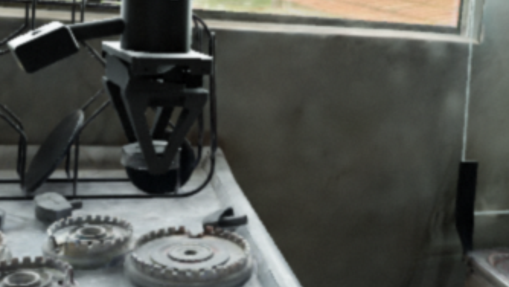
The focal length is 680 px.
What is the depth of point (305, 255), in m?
0.903
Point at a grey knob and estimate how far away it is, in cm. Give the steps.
Position in the image: (49, 203)
Opposite edges: (35, 209), (81, 209)
Size in pixels = 81 − 35 = 46 px
True size ≈ 4.0 cm
Depth = focal length × true size ÷ size in pixels = 680 × 4.0 ÷ 46 = 59.1 cm
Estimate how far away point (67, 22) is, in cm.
75.7
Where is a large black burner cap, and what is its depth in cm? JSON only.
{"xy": [60, 141], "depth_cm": 66.7}
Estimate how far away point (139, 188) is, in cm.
69.3
